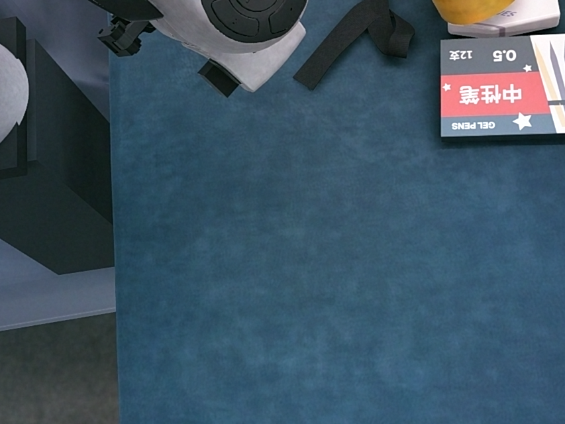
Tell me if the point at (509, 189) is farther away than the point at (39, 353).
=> Nope
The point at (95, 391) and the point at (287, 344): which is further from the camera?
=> The point at (95, 391)
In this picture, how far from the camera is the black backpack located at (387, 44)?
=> 93.3 cm
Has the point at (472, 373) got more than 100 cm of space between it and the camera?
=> Nope
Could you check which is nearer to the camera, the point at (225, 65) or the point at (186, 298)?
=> The point at (225, 65)
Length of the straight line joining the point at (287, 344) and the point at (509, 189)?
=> 24.6 cm
